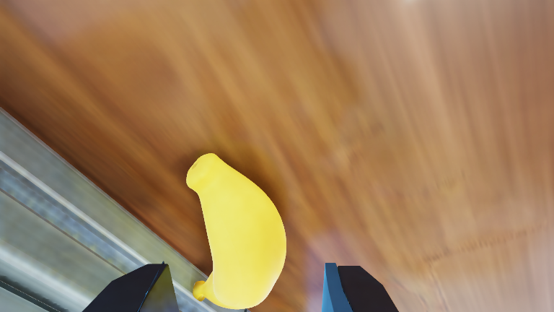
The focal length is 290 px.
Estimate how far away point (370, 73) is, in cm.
8.7
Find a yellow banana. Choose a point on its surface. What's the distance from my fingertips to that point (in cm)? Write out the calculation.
Where the fingertips would meet: pixel (247, 293), depth ≈ 8.7 cm
Yellow banana: pixel (254, 253), depth ≈ 9.8 cm
Forward = object depth − fingertip depth = 9.8 − 8.7 = 1.1 cm
Right of the fingertips ≈ 0.1 cm
Down from the fingertips ≈ -0.8 cm
Total distance = √(forward² + right² + down²) = √(1.1² + 0.1² + (-0.8)²) = 1.4 cm
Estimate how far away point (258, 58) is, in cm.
8.6
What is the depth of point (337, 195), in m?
0.116
